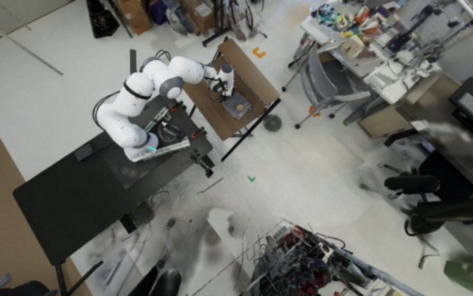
**Question:** What's the minimum gripper opening that fits around the grey towel? In m, please. Format: JSON
**Answer:** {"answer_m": 0.18}

**Question:** Give the depth of the chair located at (329,92) relative to the camera. In m, please. Format: JSON
**Answer:** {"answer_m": 1.49}

